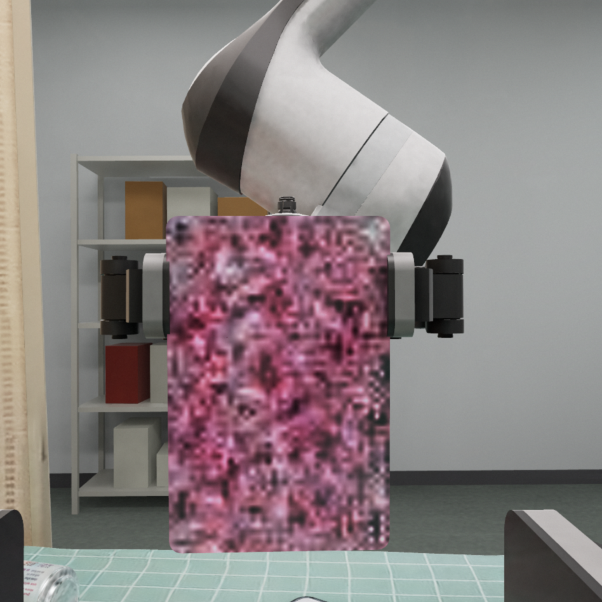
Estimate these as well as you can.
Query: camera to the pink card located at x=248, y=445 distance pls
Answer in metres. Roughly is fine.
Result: About 0.17 metres from the camera.
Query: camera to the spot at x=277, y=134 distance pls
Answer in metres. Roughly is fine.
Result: About 0.39 metres from the camera.
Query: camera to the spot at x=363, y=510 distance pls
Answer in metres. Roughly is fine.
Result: About 0.18 metres from the camera.
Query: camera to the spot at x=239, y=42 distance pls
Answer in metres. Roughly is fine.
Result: About 0.40 metres from the camera.
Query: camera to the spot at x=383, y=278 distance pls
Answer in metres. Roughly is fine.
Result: About 0.17 metres from the camera.
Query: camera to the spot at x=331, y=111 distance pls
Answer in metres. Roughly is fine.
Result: About 0.40 metres from the camera.
